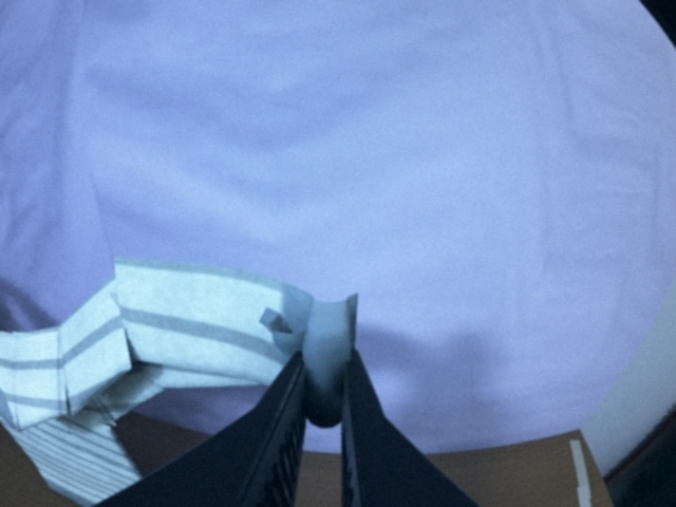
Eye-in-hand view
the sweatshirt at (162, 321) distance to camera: 10.9 centimeters
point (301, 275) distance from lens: 28.6 centimeters
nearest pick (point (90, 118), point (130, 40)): point (130, 40)
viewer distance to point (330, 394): 7.1 centimeters
